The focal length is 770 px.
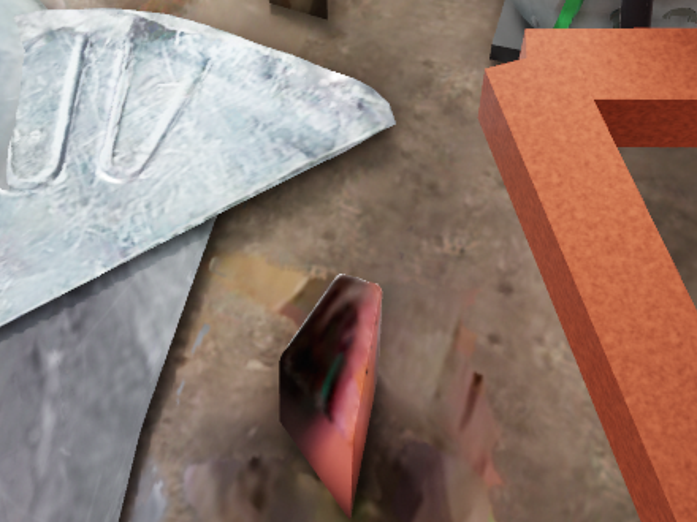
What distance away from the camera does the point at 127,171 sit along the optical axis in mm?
548

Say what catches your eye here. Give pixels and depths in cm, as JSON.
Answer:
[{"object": "red black scrap", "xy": [319, 407], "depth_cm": 45.5}, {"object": "half round metal sheet", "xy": [59, 147], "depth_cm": 56.0}]

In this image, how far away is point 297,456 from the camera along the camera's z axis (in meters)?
0.476

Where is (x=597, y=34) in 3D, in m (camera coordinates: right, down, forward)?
(0.131, -0.120, 0.402)

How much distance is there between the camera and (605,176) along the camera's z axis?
0.367 meters

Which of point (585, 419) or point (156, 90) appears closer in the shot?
point (585, 419)

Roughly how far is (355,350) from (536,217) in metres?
0.140

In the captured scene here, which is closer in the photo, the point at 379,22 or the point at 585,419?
the point at 585,419

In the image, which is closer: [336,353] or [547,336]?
[336,353]

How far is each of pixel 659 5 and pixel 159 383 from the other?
16.47 inches

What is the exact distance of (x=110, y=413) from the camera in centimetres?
48.4

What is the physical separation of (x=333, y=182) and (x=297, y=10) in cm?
16.3

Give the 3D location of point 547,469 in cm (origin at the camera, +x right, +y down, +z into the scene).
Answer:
(11.8, 12.4, 46.3)

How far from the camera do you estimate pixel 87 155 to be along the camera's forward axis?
554mm

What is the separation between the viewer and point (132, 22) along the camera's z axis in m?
0.602

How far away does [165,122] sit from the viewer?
1.853ft

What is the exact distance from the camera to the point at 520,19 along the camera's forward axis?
0.574 metres

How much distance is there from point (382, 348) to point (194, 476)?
5.58 inches
